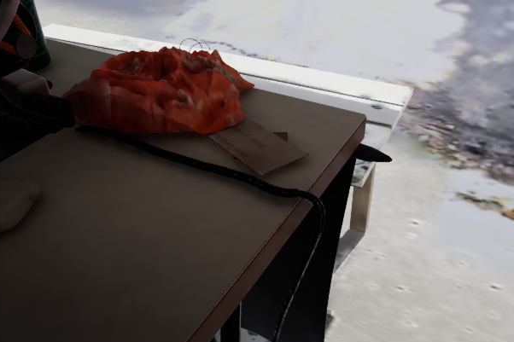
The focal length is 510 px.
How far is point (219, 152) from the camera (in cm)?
34.2
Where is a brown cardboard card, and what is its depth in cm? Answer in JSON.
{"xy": [274, 156], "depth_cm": 33.1}
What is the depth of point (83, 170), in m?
0.33
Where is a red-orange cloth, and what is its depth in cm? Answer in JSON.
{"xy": [168, 76], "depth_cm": 37.1}
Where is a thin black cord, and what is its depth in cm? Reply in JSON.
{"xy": [311, 199], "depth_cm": 29.7}
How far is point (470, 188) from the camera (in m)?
1.72
